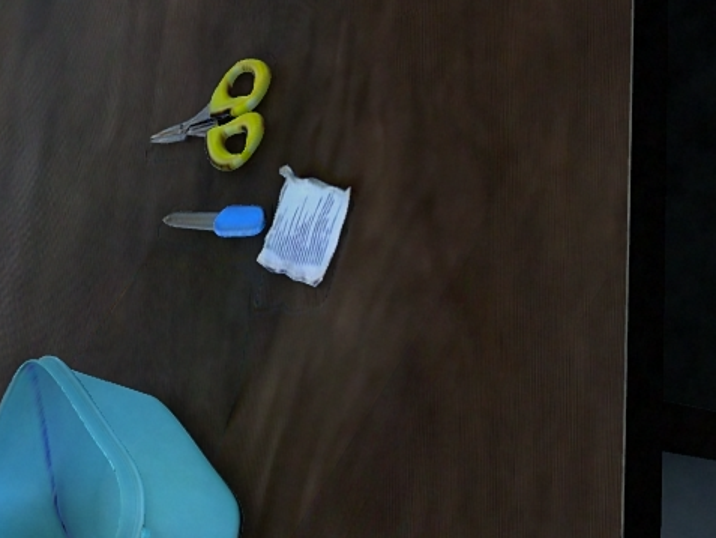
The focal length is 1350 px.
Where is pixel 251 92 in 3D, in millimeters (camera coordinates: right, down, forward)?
(-50, -83, 633)

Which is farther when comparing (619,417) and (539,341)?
(539,341)

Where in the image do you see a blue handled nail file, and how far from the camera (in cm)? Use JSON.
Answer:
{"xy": [242, 223], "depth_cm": 61.0}

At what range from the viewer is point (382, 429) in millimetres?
512

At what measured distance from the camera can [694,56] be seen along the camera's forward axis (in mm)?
1390

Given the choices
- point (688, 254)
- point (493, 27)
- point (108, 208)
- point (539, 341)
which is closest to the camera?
point (539, 341)

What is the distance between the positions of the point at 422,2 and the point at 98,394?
8.60 inches

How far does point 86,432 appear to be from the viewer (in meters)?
0.645

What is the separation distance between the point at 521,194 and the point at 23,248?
41.1 cm

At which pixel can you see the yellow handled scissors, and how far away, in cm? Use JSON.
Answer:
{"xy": [225, 104], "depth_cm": 63.7}

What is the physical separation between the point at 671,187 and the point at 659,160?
95.7cm

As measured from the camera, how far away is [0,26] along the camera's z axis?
0.899m

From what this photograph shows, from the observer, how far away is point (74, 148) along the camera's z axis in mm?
772

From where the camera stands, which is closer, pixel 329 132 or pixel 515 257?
pixel 515 257

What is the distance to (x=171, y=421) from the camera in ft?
2.006

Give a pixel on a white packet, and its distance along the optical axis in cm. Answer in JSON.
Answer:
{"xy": [311, 235], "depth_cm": 56.2}

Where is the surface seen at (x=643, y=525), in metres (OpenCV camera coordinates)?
(0.089, 0.080, 0.421)

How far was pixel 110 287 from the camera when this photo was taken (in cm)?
70.4

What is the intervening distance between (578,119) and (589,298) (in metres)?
0.064

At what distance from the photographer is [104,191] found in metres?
0.732
